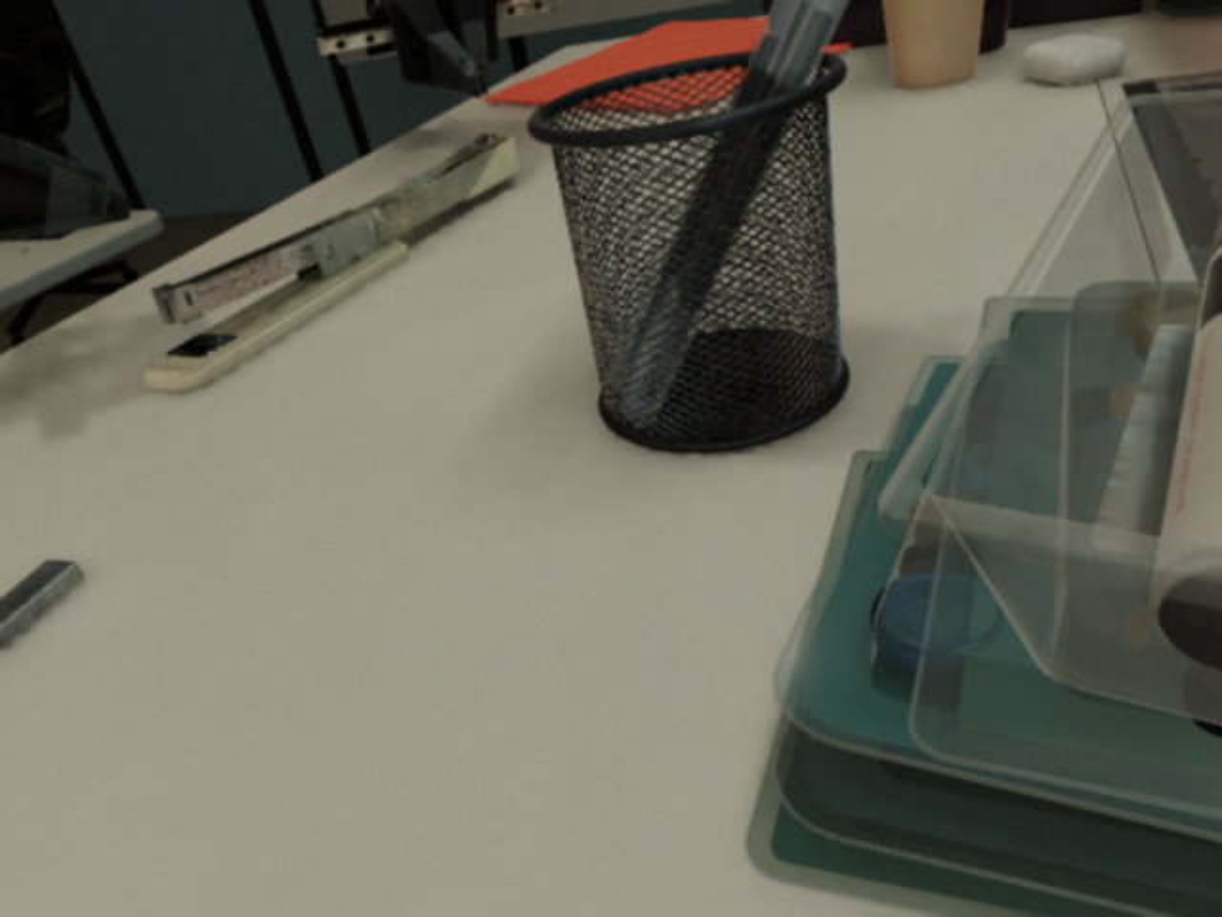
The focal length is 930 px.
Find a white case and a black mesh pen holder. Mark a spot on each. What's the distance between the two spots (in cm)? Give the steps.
White case: pixel (1049, 58), depth ≈ 57.0 cm
Black mesh pen holder: pixel (741, 398), depth ≈ 30.6 cm
Gap across the image ≈ 31.8 cm
Depth gap = 57.0 - 30.6 = 26.4 cm
Straight-line distance = sqrt(gap across the image^2 + depth gap^2) = sqrt(31.8^2 + 26.4^2) = 41.3 cm
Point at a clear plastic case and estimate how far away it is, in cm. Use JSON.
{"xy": [1165, 635], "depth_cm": 9.8}
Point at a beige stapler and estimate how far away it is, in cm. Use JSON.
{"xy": [319, 258], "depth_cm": 47.5}
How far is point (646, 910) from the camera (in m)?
0.163
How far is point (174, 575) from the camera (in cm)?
28.4
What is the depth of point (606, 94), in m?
0.303
